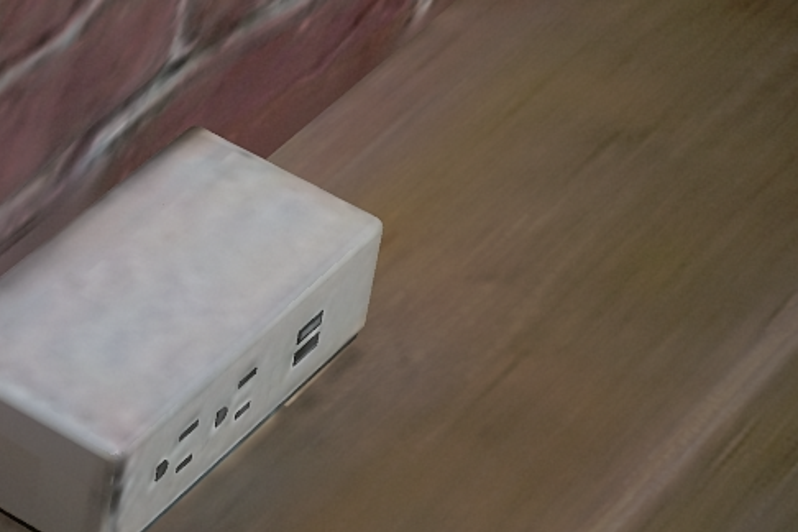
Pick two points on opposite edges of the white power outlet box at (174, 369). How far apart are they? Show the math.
Actual span ≈ 8.2 cm
Edges: (52, 236), (242, 443)
Apparent span = √((242 − 52)² + (443 − 236)²) = 281 px
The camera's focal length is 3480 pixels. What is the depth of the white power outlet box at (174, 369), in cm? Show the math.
Distance = focal length × actual span / apparent span = 3480 × 8.2 / 281 = 101.6 cm
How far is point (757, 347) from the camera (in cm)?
109.8
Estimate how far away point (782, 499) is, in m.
1.05
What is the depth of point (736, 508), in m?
1.04
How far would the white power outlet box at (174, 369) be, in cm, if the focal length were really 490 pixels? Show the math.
Distance = focal length × actual span / apparent span = 490 × 8.2 / 281 = 14.3 cm
